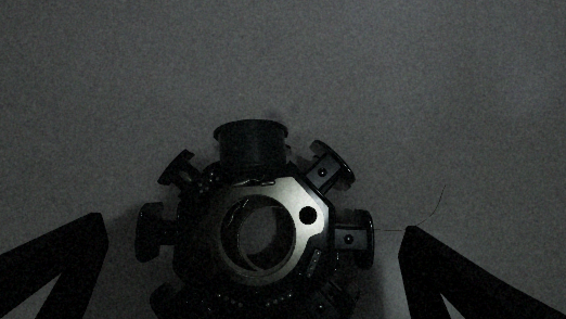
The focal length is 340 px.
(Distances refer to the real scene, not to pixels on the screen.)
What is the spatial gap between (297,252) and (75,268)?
71 mm

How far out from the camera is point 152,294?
0.12 metres

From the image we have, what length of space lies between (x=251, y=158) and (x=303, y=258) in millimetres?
42

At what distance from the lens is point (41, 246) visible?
3.07 inches

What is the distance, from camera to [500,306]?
0.07 meters

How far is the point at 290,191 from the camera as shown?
12.8 cm

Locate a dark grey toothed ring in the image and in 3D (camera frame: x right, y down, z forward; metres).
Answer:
(242,153), at (-0.014, -0.002, 0.118)

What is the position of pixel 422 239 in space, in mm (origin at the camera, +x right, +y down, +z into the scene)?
(39, 23, 96)

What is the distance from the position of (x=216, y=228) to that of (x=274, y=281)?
0.095 feet

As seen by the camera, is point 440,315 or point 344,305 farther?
point 344,305

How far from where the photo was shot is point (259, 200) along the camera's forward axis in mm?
153

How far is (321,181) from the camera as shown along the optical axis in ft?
0.42

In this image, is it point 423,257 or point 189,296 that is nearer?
point 423,257

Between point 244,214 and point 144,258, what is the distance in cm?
4.6

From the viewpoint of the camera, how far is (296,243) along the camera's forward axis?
0.414 ft

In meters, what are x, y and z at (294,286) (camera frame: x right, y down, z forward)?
(0.004, 0.046, 0.123)

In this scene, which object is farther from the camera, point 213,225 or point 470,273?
point 213,225

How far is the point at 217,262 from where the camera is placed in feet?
0.41
